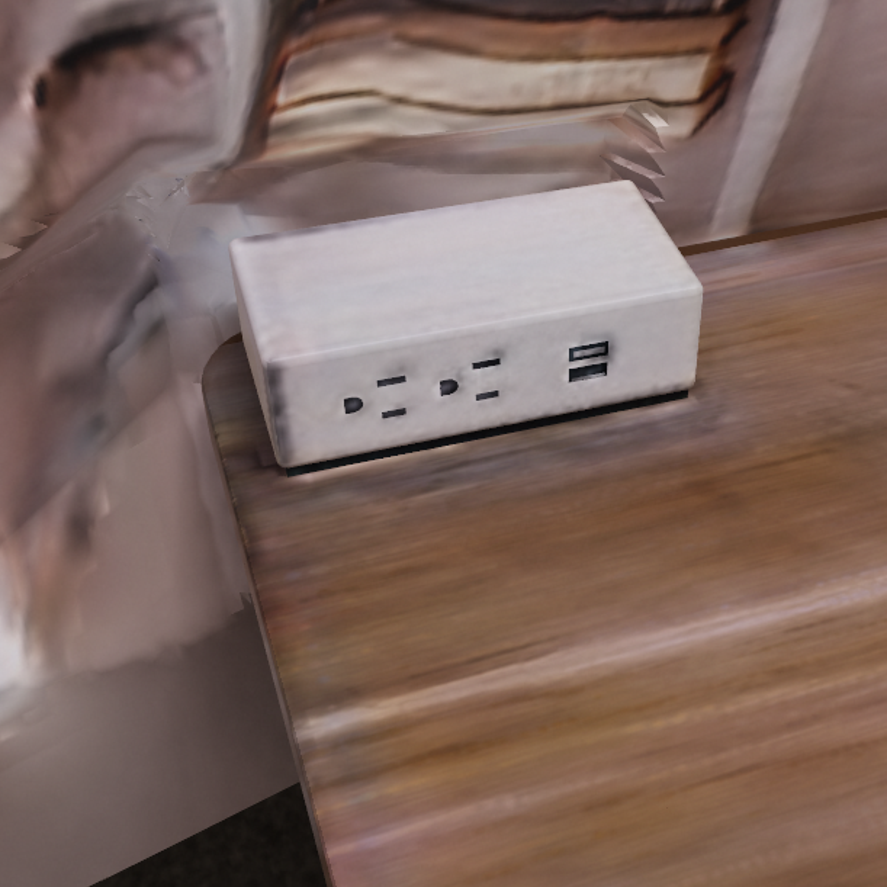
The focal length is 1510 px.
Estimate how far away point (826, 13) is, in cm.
50.9
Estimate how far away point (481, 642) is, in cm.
43.0
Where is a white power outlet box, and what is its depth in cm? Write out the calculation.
Location: (569, 301)
Endpoints: (248, 360), (693, 272)
Size in the image = √((693 − 248)² + (360 − 272)²) = 454 px
Real size ≈ 14.2 cm
Distance from the camera = focal length × real size / size in the image = 1510 × 14.2 / 454 = 47.2 cm
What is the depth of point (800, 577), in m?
0.46
